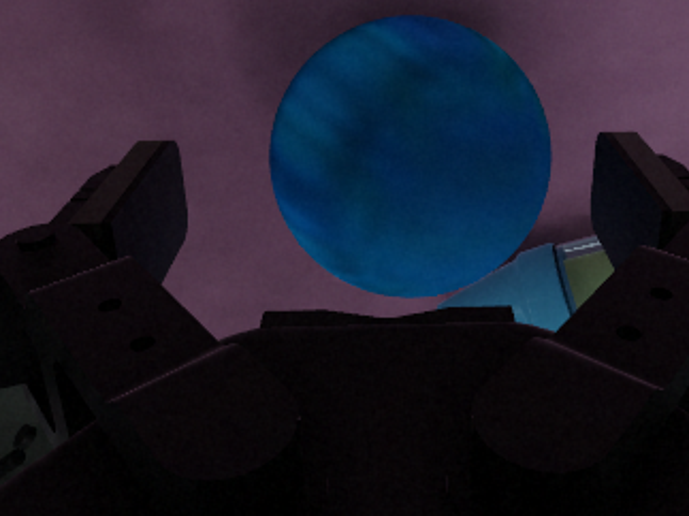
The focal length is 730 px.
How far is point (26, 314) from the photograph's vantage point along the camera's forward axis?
0.095 meters

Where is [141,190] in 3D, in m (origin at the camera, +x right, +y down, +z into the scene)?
(-0.034, -0.013, 0.128)

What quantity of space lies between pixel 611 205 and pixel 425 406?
0.249ft

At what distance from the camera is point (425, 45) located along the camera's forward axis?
14.0cm

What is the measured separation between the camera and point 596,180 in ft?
0.473

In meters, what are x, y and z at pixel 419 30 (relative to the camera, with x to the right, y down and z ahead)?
(0.016, -0.048, 0.143)

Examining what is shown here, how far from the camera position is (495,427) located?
62 mm

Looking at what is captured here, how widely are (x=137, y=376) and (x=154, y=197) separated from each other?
0.066 metres

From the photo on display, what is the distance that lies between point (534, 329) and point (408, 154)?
0.056 metres

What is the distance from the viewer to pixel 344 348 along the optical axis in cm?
8.6

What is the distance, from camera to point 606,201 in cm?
13.8

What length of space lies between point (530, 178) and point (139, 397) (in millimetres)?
98

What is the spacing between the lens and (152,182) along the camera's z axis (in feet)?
0.438

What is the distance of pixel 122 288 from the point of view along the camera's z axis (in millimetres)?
88
